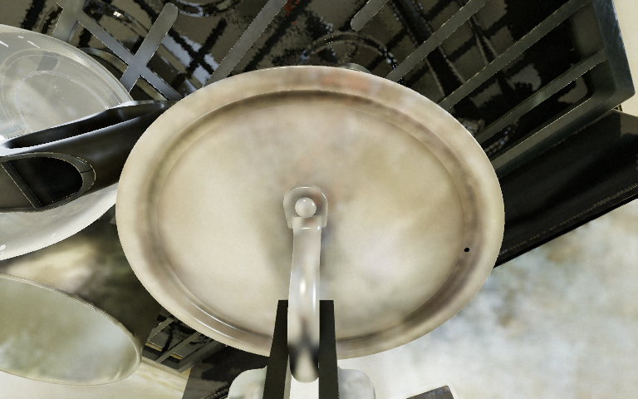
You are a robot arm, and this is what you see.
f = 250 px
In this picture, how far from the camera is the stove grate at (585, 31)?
197 millimeters
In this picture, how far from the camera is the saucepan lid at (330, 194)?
108 millimeters
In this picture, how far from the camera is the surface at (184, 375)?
563 millimeters
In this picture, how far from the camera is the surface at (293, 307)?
90 millimeters
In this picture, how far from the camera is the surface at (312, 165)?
105 millimeters
